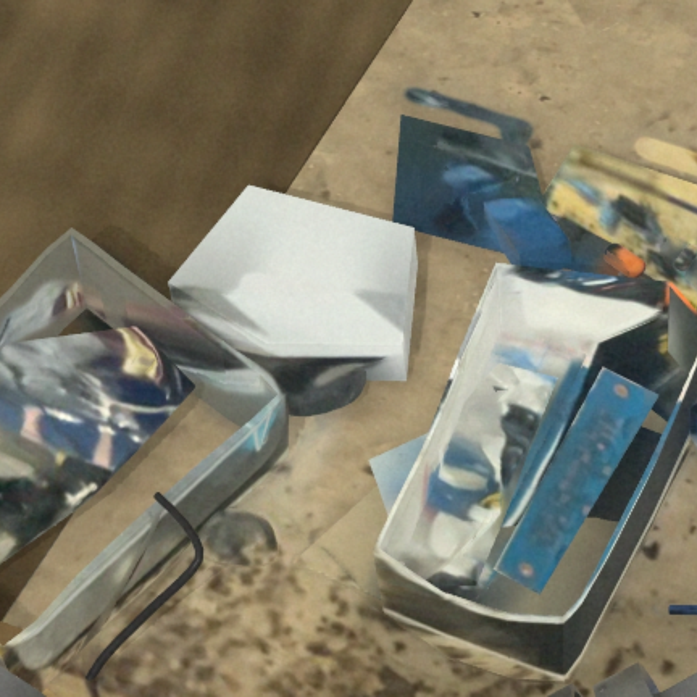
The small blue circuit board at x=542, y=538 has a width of 0.03 metres.
